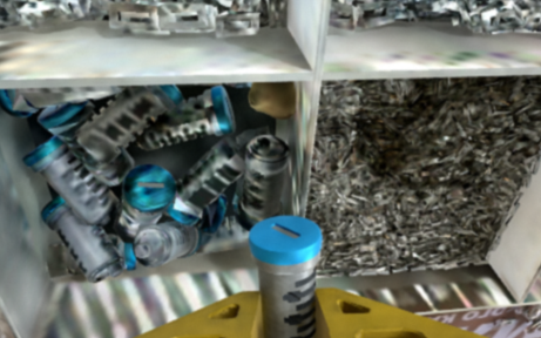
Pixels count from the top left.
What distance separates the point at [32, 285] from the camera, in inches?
It's roughly 5 inches from the lens.
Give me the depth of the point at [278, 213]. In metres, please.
The point at [278, 213] sits about 0.13 metres away.
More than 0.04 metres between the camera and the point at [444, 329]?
yes
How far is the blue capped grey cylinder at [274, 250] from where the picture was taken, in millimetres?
It's about 78 millimetres away.
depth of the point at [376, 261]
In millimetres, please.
It's about 149 millimetres away.
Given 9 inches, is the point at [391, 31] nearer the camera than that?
yes
